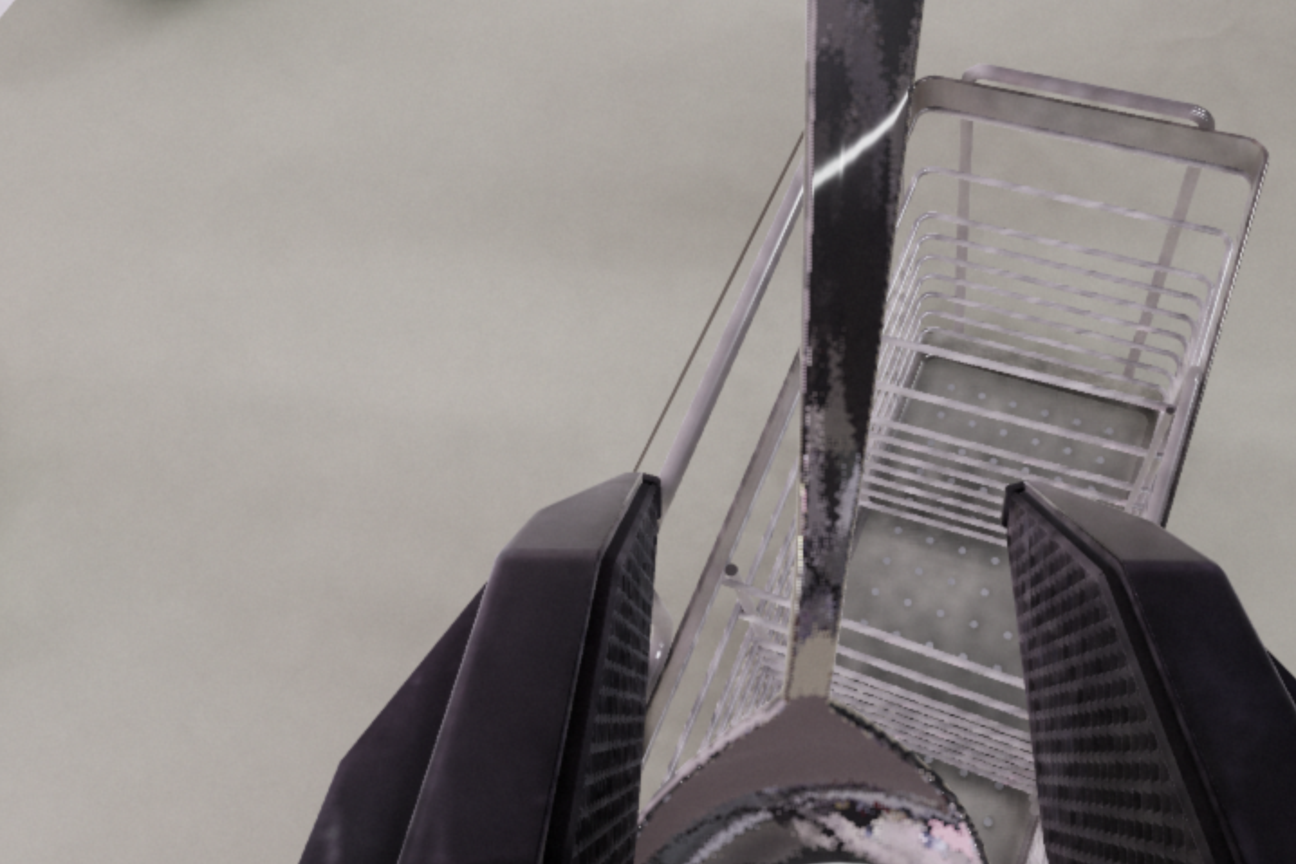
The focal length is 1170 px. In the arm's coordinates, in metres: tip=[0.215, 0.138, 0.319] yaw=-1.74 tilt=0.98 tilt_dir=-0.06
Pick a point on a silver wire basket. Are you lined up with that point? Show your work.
Silver wire basket: at (899, 599)
Where the gripper would land if lowered vertically: (904, 842)
Error right in the picture ≈ 0.001 m
Error up in the picture ≈ 0.071 m
Picture right, in the arm's axes = (cos(yaw), sin(yaw)) = (cos(-1.74), sin(-1.74)) = (-0.168, -0.986)
Picture up, in the arm's axes = (-sin(yaw), cos(yaw)) = (0.986, -0.168)
Move = error right × picture right + error up × picture up = 0.001 × (-0.168, -0.986) + 0.071 × (0.986, -0.168) = (0.070, -0.013) m
Target = tip + move = (0.215, 0.138) + (0.070, -0.013) = (0.285, 0.125) m
Length of the move = √(0.070² + (-0.013)²) = 0.071 m
Lined up (within 0.02 m)? 0.071 ≥ 0.02, so no
